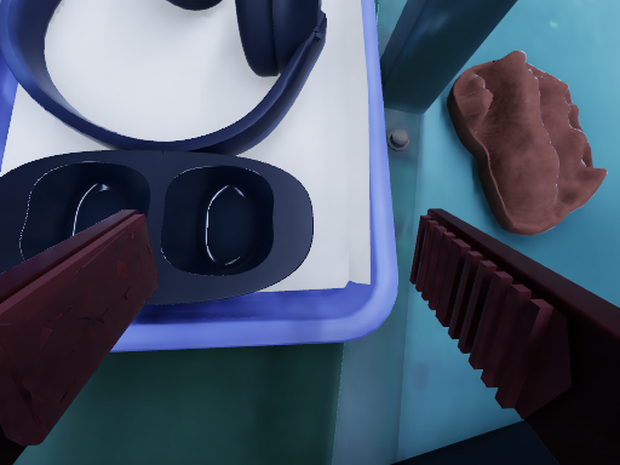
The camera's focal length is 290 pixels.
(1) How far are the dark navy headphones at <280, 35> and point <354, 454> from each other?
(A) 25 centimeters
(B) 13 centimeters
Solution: (A)
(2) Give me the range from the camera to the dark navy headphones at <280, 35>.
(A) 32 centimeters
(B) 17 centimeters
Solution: (B)
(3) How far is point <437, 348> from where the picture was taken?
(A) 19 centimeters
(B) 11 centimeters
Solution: (A)
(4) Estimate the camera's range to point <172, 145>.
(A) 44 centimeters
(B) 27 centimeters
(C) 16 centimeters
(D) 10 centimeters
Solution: (C)
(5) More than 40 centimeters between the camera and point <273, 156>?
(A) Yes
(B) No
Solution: (B)
